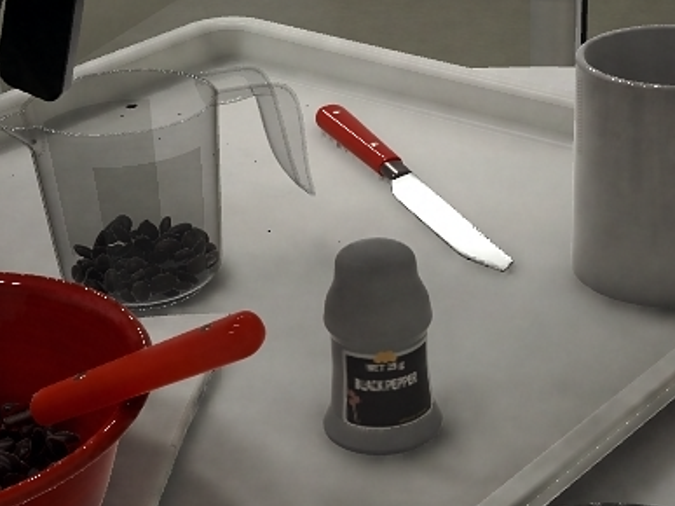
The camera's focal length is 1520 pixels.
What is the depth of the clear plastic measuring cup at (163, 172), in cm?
65.6
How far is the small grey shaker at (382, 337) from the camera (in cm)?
54.6
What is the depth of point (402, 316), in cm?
52.4
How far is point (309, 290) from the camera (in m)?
0.662
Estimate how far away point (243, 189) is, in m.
0.762
